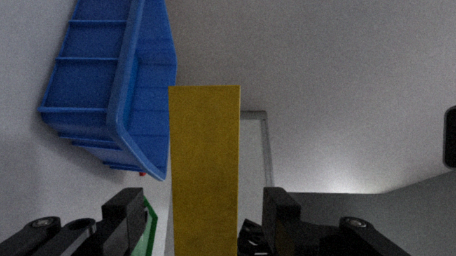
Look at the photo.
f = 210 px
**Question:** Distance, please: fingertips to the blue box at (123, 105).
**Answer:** 13 centimeters

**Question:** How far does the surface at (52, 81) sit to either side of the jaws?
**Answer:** 14 centimeters to the left

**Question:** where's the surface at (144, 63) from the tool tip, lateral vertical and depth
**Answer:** 12 centimeters to the left; 13 centimeters up; 34 centimeters forward

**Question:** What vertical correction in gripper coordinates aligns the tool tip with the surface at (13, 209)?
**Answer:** 3 centimeters down

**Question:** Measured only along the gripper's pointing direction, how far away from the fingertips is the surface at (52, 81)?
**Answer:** 12 centimeters

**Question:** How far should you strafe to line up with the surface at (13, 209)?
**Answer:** 14 centimeters to the left

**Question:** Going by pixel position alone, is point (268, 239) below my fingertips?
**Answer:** yes

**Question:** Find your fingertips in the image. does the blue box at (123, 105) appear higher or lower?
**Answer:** higher

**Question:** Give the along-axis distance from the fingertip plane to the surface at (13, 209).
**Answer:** 7 centimeters

